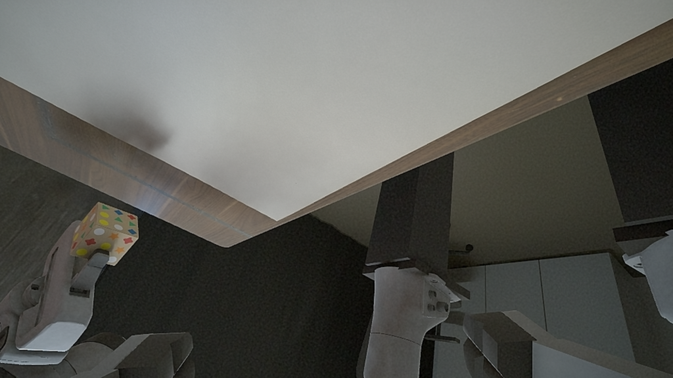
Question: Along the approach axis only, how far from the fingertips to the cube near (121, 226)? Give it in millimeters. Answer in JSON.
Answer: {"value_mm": 334}

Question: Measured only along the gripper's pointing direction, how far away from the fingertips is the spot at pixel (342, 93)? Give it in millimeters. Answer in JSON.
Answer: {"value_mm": 228}

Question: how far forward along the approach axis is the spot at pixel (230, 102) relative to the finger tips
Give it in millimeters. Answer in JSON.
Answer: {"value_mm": 289}

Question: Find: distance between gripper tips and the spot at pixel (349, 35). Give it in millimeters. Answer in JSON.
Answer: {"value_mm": 243}

